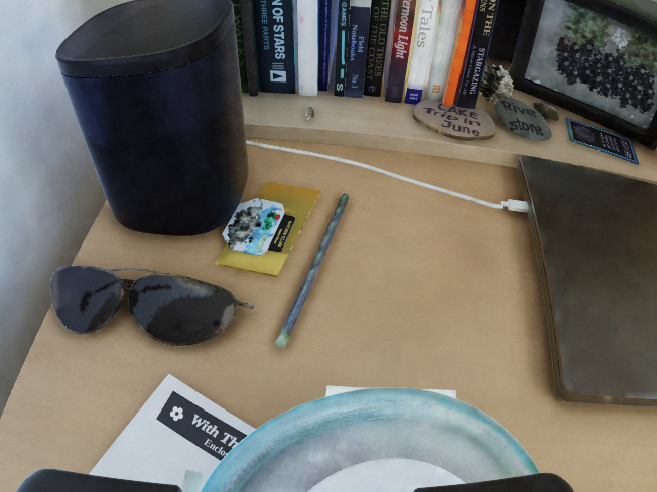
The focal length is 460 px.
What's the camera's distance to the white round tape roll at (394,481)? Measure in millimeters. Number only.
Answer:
134
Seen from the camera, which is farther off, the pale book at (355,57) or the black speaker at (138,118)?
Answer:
pale book
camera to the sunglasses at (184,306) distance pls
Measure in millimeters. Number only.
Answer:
297
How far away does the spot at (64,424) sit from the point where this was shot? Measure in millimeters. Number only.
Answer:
250
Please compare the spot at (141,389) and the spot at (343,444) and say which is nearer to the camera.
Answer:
spot at (343,444)
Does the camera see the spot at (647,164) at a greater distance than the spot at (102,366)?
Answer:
Yes.
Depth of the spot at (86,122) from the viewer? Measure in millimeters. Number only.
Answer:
280
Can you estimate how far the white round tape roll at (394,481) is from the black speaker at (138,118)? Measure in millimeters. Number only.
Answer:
254
